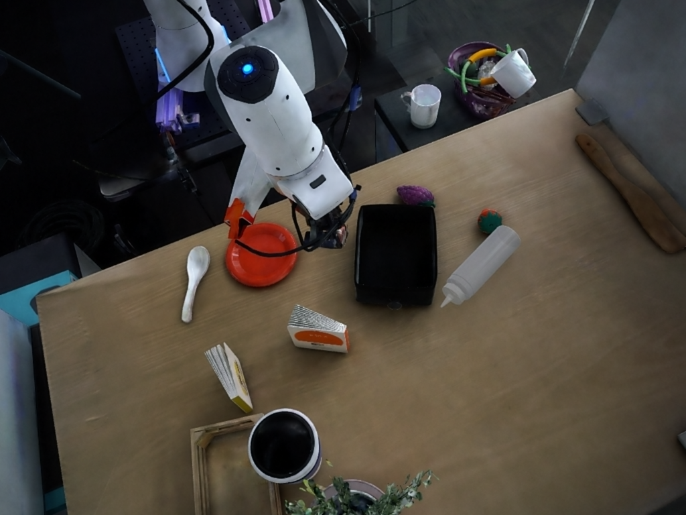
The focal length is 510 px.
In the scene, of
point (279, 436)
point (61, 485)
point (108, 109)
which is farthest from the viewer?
point (108, 109)

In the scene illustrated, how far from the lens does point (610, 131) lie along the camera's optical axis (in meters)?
1.051

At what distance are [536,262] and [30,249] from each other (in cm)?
112.0

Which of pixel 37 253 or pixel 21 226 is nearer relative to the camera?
pixel 37 253

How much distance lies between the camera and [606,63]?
101.6 centimetres

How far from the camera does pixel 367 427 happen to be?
2.639 feet

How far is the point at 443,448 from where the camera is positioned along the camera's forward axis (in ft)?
2.568

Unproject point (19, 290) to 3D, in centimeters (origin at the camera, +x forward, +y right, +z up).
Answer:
(109.4, -69.5, -7.1)

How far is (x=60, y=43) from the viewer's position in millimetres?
1289

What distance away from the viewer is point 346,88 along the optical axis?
1.159m

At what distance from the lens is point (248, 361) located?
0.866 meters

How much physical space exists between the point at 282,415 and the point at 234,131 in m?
0.368

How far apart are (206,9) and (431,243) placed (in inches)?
24.72

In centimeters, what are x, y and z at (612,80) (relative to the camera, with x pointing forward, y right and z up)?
(101.8, 53.8, 35.2)

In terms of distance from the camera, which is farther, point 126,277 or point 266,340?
point 126,277

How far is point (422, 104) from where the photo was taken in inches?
51.70

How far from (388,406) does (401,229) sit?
1.067ft
